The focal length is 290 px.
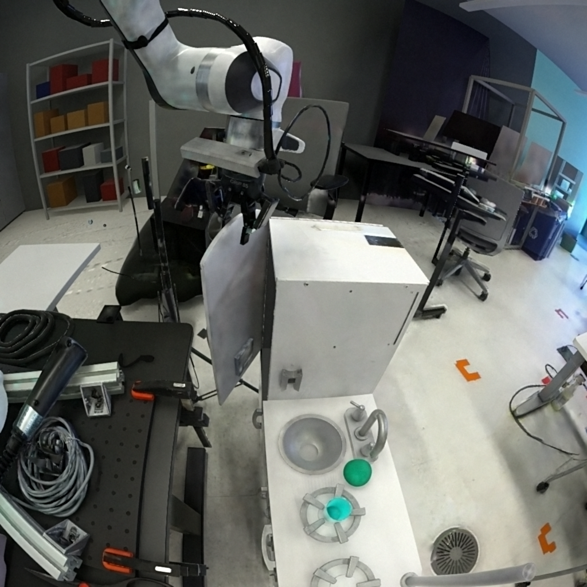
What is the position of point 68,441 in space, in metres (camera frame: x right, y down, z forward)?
(-0.314, 0.207, 0.283)

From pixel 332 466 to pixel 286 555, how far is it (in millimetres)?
231

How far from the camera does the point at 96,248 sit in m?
0.851

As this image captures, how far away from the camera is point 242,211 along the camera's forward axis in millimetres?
480

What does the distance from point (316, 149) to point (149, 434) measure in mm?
1423

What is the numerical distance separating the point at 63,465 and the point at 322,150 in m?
1.530

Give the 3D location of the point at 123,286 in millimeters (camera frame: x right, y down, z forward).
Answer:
(-938, -36, 1421)

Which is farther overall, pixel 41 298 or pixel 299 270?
pixel 41 298

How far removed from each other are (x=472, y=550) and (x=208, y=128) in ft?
8.608

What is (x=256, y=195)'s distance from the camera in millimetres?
463

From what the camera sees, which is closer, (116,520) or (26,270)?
(116,520)

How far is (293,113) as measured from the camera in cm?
130.1

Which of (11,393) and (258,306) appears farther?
(258,306)

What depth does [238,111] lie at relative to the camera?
310 millimetres

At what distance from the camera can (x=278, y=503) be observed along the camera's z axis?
0.504m

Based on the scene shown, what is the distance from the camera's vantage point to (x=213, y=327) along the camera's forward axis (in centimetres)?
58.8

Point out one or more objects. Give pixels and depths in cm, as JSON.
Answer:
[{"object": "gray sink bowl", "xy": [321, 442], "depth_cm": 68.3}, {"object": "toy fridge door", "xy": [229, 270], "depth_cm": 57.3}, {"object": "teal cup", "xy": [331, 513], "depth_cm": 48.2}, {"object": "tap spout", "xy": [368, 425], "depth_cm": 59.4}]

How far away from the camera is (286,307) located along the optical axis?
0.518 m
